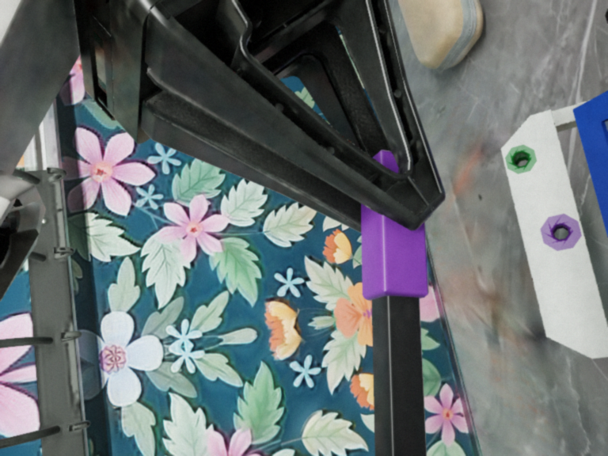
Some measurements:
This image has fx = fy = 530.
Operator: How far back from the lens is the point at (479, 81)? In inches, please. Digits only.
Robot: 18.9
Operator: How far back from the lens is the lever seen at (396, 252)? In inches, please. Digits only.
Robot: 5.3
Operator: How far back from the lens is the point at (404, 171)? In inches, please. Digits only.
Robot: 5.4
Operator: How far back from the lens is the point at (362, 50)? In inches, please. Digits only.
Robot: 5.5
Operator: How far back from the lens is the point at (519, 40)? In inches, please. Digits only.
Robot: 16.9
